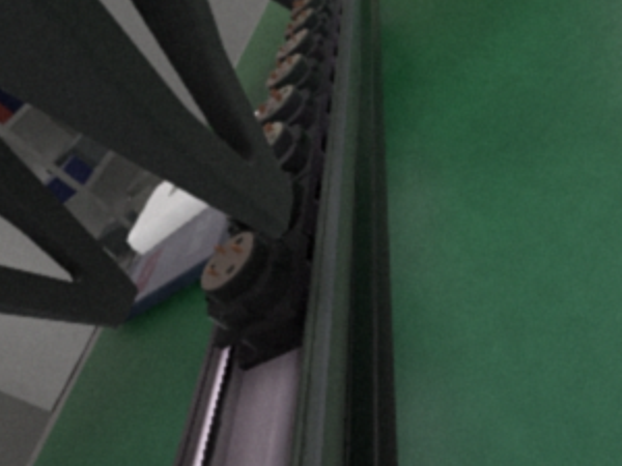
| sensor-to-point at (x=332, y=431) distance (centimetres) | 12.2 |
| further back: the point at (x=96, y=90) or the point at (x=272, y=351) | point at (x=272, y=351) |
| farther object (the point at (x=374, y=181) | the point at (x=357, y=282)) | point at (x=374, y=181) |
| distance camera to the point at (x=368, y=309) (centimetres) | 17.4 |
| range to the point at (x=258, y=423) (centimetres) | 16.0 |
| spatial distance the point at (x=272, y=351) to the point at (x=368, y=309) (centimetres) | 4.0 |
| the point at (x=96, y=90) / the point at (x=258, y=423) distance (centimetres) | 12.4 |
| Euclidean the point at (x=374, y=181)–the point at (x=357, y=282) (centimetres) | 8.6 |
